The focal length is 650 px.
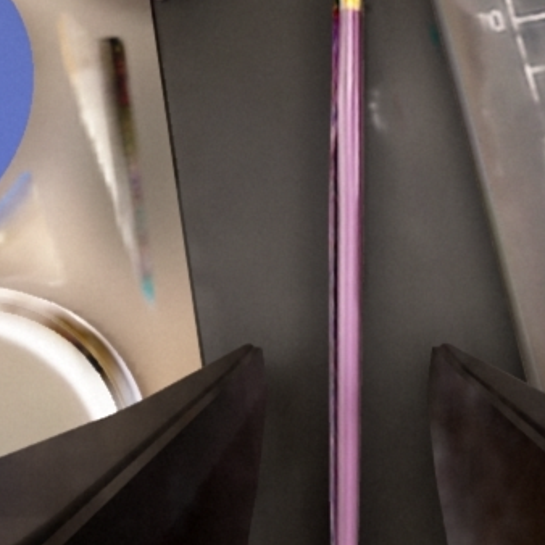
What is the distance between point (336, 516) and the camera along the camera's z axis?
0.356 feet

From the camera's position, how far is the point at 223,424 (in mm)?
69

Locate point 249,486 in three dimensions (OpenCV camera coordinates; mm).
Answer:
(-3, 26, 86)

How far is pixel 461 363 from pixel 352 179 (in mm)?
45

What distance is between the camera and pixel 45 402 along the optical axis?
0.136 m

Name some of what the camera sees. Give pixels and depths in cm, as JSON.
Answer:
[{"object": "purple paintbrush", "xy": [347, 526], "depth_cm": 10.8}]

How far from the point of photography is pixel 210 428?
6.3cm

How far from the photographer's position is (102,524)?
0.128 ft

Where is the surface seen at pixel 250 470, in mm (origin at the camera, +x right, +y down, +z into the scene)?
(-2, 25, 87)

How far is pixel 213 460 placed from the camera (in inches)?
2.58

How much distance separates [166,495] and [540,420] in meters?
0.029

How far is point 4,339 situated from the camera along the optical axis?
138mm

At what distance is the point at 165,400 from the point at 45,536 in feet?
0.087

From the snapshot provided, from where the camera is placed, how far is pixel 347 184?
0.111 m
